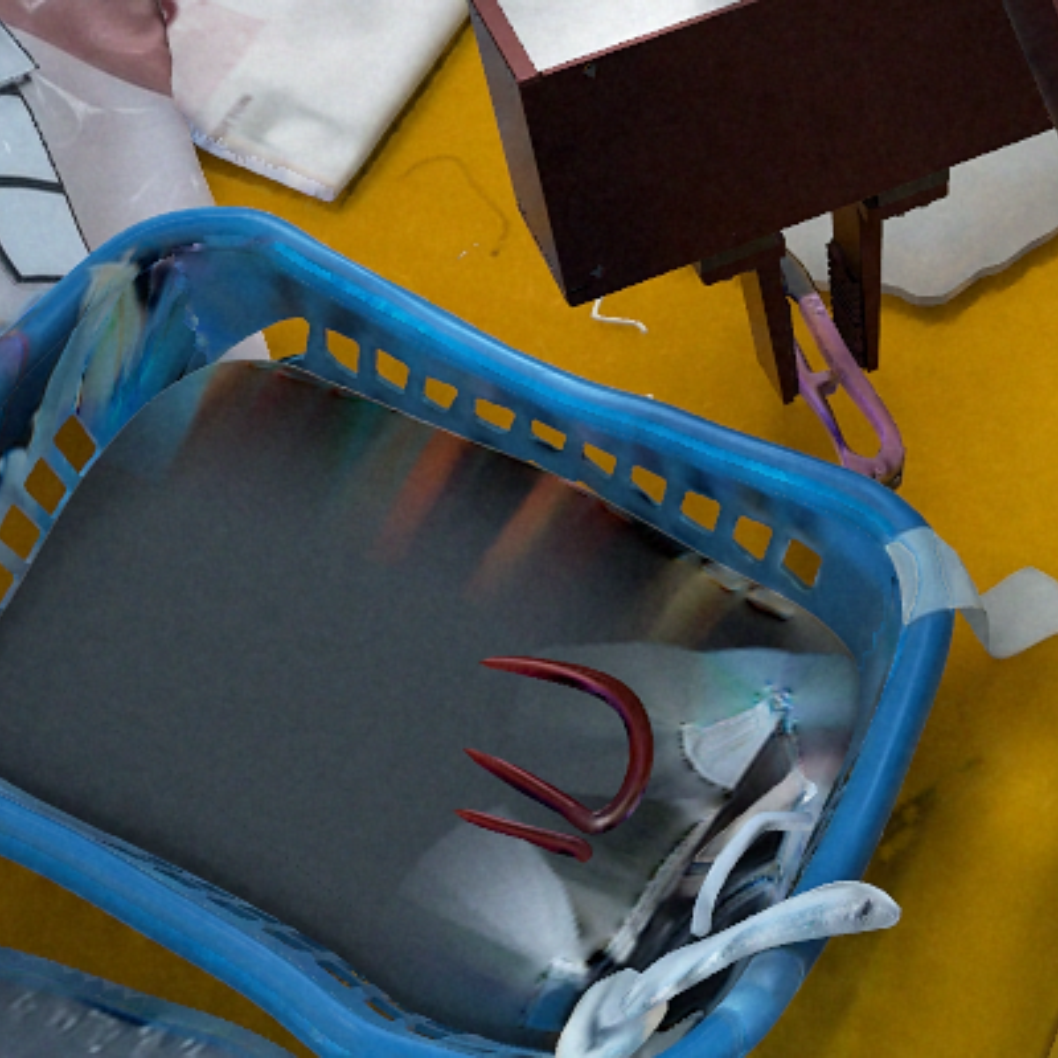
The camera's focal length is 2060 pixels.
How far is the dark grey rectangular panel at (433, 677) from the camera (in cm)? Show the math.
True span: about 15.9 cm
Opposite edges: (292, 928), (551, 470)
Span in the image = sqrt((551 - 292)^2 + (928 - 470)^2) = 526 px
Distance from the camera = focal length * true span / span in the image = 2060 * 15.9 / 526 = 62.3 cm
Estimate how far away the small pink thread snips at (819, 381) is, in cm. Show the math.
True span: about 2.1 cm
Opposite edges: (799, 393), (854, 362)
Span in the image = sqrt((854 - 799)^2 + (393 - 362)^2) = 63 px
Distance from the camera = focal length * true span / span in the image = 2060 * 2.1 / 63 = 68.7 cm
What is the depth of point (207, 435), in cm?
65.6
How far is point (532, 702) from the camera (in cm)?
61.3
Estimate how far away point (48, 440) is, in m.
0.639
